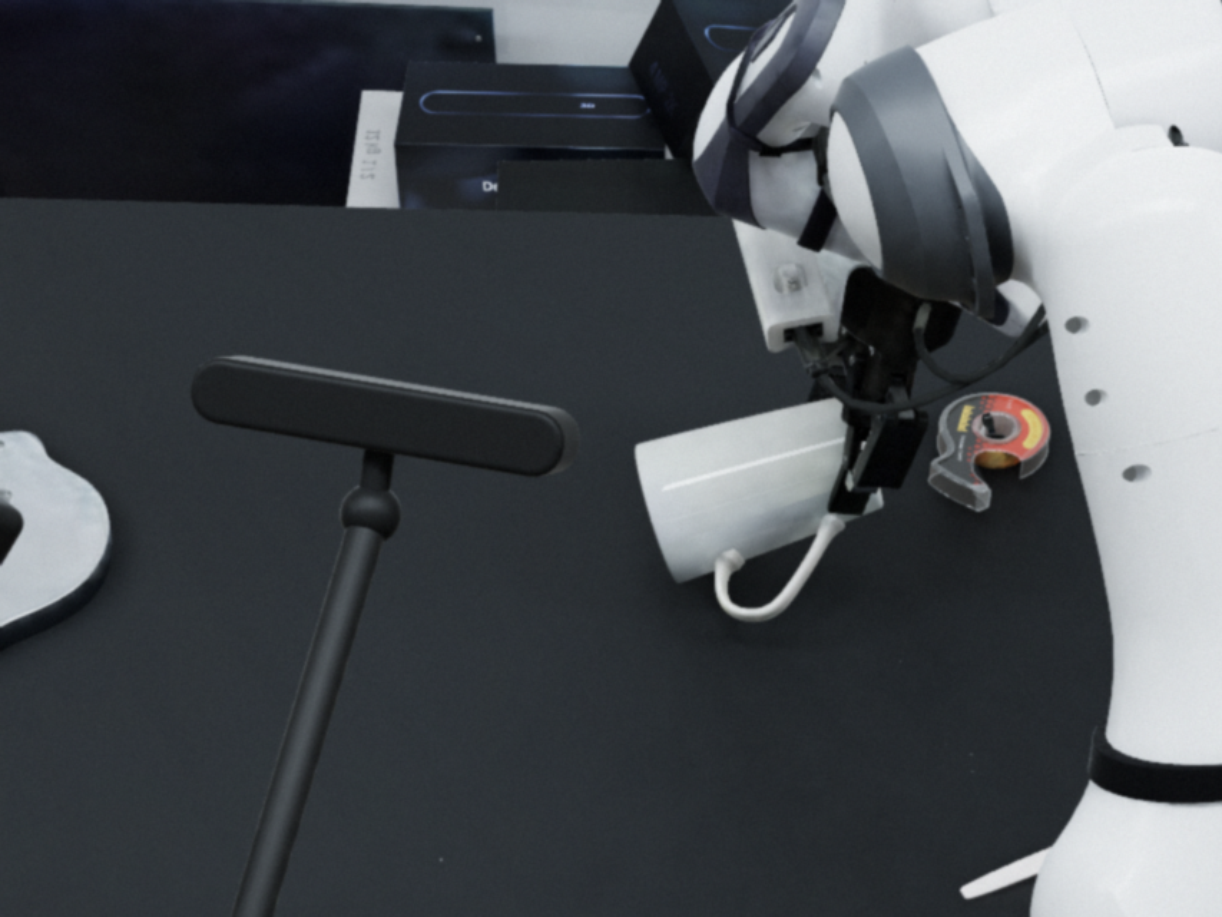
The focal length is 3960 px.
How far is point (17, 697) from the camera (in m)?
2.28
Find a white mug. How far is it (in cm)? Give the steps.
Pixel: (709, 515)
Endpoints: (735, 419), (783, 610)
Apparent size = √((783 - 735)² + (610 - 419)²) = 197 px
Physical size ≈ 11.4 cm
Distance = focal length × physical size / apparent size = 3960 × 11.4 / 197 = 229.2 cm
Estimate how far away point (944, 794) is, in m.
2.22
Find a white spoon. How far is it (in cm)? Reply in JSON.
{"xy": [1020, 873], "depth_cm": 216.6}
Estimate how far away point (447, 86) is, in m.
2.92
